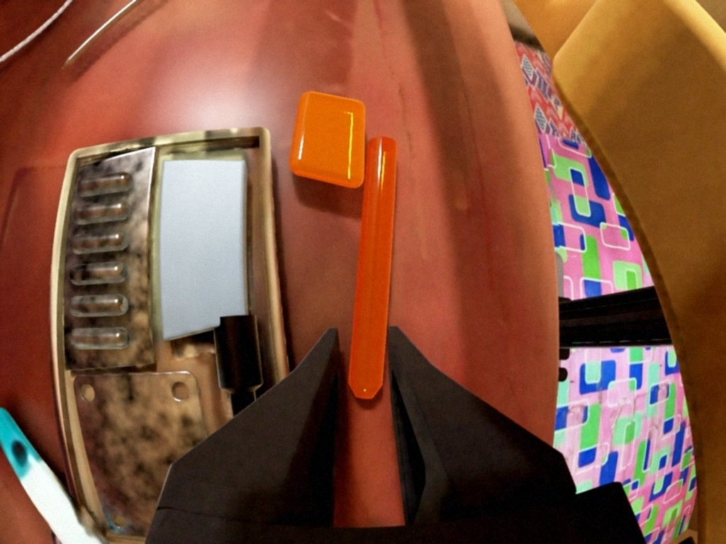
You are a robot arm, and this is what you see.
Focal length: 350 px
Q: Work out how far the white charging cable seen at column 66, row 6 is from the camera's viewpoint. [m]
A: Roughly 0.119 m from the viewpoint.
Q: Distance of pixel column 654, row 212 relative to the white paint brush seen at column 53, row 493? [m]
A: ~0.170 m
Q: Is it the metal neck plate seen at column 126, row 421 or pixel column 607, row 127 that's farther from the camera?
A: It would be the metal neck plate seen at column 126, row 421.
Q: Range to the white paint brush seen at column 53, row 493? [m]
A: The depth is 0.076 m.
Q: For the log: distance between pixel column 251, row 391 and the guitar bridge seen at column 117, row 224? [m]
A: Approximately 0.075 m.
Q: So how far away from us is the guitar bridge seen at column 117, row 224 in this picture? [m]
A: Close to 0.103 m.
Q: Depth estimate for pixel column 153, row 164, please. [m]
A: Estimated at 0.109 m.
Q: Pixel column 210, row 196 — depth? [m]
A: Its depth is about 0.106 m.
